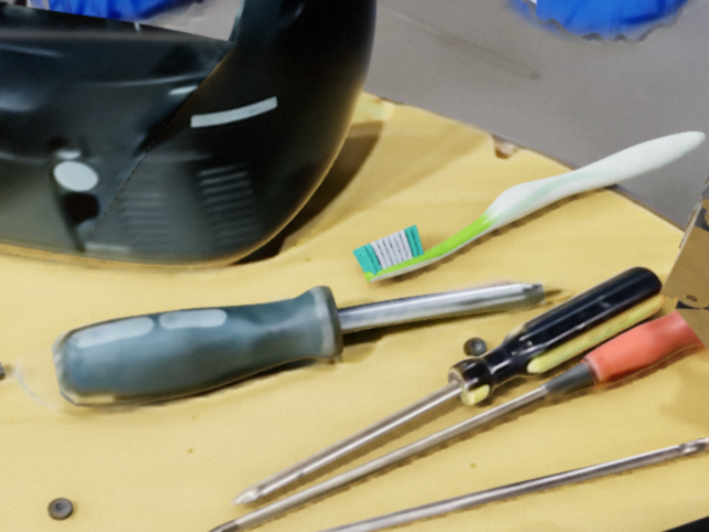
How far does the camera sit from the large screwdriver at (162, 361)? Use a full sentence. The image puts the large screwdriver at (162, 361) at a depth of 33.4 inches.
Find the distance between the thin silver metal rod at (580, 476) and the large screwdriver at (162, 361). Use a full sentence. In the real scene, the thin silver metal rod at (580, 476) and the large screwdriver at (162, 361) are separated by 6.3 inches, point to point.
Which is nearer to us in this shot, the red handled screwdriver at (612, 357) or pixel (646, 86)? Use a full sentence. From the camera's viewpoint, the closer of the red handled screwdriver at (612, 357) and pixel (646, 86) is the red handled screwdriver at (612, 357).
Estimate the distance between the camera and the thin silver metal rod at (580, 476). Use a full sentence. From the look of it, the thin silver metal rod at (580, 476) is 32.5 inches from the camera.
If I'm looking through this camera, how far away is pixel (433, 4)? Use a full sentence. Relative to the camera, pixel (433, 4) sits at a depth of 91.0 inches.
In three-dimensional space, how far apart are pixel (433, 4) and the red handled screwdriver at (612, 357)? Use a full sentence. The distance from pixel (433, 4) to the red handled screwdriver at (612, 357) is 58.5 inches.
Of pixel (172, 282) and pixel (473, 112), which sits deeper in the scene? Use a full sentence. In terms of distance to the camera, between pixel (172, 282) and pixel (473, 112) the larger belongs to pixel (473, 112).
